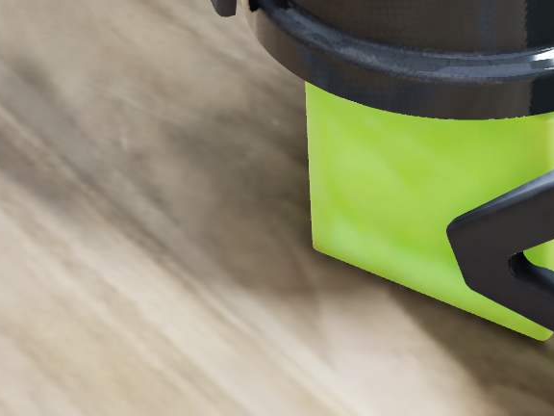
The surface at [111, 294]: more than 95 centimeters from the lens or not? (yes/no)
No.

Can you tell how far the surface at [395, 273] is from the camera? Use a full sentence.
The surface at [395, 273] is at a depth of 51.2 centimeters.

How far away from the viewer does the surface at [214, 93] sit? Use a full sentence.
The surface at [214, 93] has a depth from the camera of 56.7 centimeters.

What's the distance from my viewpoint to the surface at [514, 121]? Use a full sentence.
The surface at [514, 121] appears at a camera distance of 47.0 centimeters.

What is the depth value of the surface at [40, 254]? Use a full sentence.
The camera is separated from the surface at [40, 254] by 52.6 centimeters.

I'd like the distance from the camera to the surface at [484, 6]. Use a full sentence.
The distance from the camera to the surface at [484, 6] comes out to 45.5 centimeters.

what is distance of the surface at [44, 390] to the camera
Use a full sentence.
Relative to the camera, the surface at [44, 390] sits at a depth of 49.3 centimeters.

